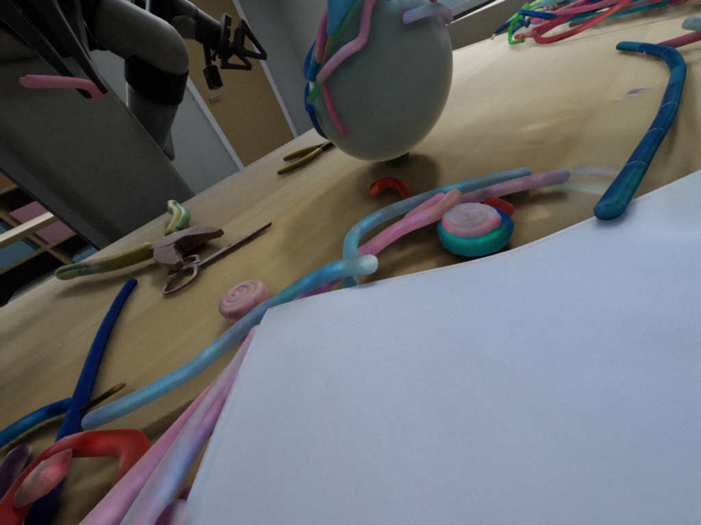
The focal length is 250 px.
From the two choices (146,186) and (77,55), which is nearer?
(77,55)

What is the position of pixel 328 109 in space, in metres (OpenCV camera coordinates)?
(-0.013, -0.094, 0.152)

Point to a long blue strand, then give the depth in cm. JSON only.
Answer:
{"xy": [623, 186], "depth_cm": 7.2}

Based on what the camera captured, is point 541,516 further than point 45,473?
No

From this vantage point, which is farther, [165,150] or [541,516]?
[165,150]

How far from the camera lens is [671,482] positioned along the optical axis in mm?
27

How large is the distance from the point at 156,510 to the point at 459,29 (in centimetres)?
92.6

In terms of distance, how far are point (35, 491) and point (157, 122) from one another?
2.043 feet

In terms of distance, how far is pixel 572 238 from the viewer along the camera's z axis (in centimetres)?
7.0

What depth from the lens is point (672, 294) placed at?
0.046m

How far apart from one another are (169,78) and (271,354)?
58.4 cm

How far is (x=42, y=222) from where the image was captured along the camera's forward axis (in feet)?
3.663

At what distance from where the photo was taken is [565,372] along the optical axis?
0.039m

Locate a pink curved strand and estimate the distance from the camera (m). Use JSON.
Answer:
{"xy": [27, 82], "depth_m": 0.104}

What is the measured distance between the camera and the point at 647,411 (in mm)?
33

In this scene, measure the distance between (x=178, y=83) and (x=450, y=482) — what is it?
0.633 metres

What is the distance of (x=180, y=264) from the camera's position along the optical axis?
17.6 centimetres

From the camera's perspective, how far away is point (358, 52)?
133mm

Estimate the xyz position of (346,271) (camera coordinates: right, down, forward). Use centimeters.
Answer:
(-0.2, 0.3, 8.5)
